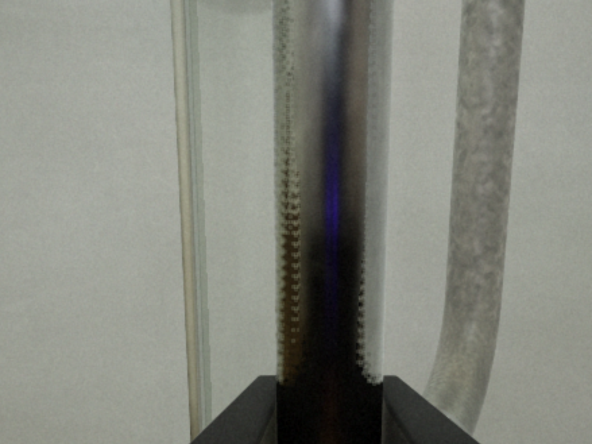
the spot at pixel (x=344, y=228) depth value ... 8.9 cm
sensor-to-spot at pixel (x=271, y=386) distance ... 11.0 cm
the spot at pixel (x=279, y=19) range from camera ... 8.6 cm
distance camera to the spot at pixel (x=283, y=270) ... 9.5 cm
